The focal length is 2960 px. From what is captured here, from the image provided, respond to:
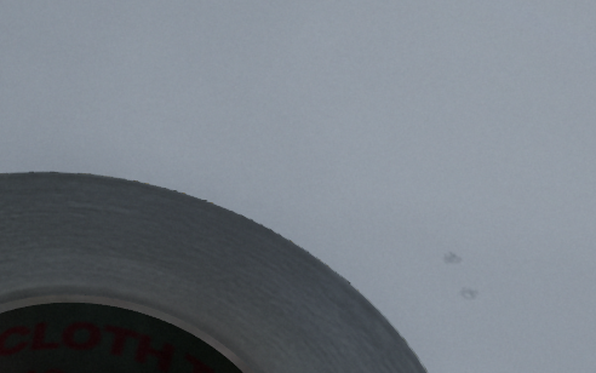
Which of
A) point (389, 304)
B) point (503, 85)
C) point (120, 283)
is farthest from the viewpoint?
point (503, 85)

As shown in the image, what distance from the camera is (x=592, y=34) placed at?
2.381 ft

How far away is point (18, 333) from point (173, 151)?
110 mm

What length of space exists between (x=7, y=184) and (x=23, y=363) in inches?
1.41

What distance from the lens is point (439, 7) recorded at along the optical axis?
0.721 meters

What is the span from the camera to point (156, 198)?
0.591 metres

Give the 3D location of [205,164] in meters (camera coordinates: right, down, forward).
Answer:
(-0.021, -0.005, 0.670)

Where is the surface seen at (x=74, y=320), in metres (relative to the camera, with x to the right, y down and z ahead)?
(-0.043, 0.026, 0.572)

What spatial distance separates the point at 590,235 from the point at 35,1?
140mm

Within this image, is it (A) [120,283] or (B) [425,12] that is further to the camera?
(B) [425,12]

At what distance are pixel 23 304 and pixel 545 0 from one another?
8.36 inches

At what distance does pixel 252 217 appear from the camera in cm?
66.2

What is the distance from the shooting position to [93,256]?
0.577 metres

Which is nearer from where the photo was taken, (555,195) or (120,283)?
(120,283)

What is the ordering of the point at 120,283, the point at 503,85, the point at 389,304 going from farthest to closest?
the point at 503,85
the point at 389,304
the point at 120,283

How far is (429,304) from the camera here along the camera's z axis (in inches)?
25.81

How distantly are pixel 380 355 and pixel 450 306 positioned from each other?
8.3 centimetres

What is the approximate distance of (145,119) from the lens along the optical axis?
2.218 feet

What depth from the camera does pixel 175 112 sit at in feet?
2.229

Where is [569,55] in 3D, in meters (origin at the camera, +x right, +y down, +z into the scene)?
(0.066, -0.032, 0.719)

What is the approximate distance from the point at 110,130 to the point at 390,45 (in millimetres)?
77

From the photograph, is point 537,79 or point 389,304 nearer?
point 389,304

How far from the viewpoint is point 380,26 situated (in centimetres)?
71.2
